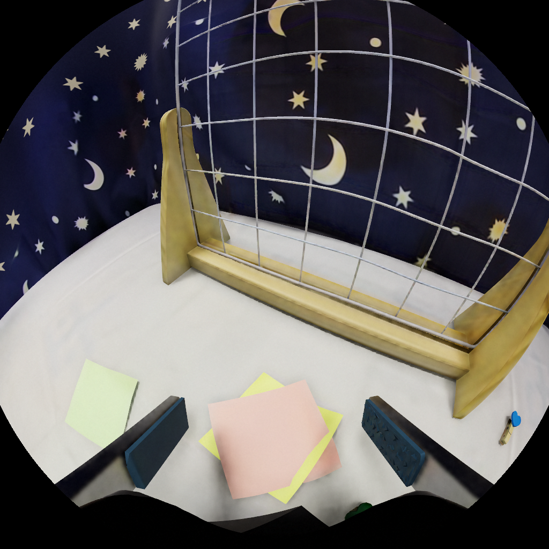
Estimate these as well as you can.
[request] Depth to the pink sticky note at x=294, y=418, please. Report lengths in inches. Round it.
[reply] 5 in
[request] Would the yellow sticky note at x=281, y=495 be farther from the viewpoint than the green sticky note at x=110, y=399?
[reply] No
[request] Depth reading at the white wire grid panel at x=313, y=288? Report lengths in inches. Round it.
[reply] 8 in
[request] Need depth of point x=381, y=266 from the camera. Report lengths in inches. Round it.
[reply] 6 in
[request] Estimate the distance between the camera and point x=165, y=197. Report lengths in inches. Round it.
[reply] 8 in
[request] How far back from the lens is point x=102, y=416? Report lengths in inches. Round it.
[reply] 4 in
[request] How far into the scene is point x=213, y=233, counting from the camera? Report lengths in inches. Round it.
[reply] 11 in
